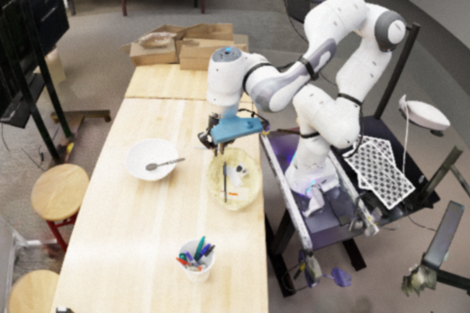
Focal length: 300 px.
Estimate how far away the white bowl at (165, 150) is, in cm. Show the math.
Actual span ≈ 16.7 cm
Opposite edges: (125, 159), (175, 159)
Span in the image = 175 - 125 = 50 px
Distance from the camera = focal length · actual span / span in the image = 300 · 16.7 / 50 = 100.2 cm
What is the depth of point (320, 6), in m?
0.68
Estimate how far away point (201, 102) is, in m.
1.25
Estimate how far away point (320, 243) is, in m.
0.96
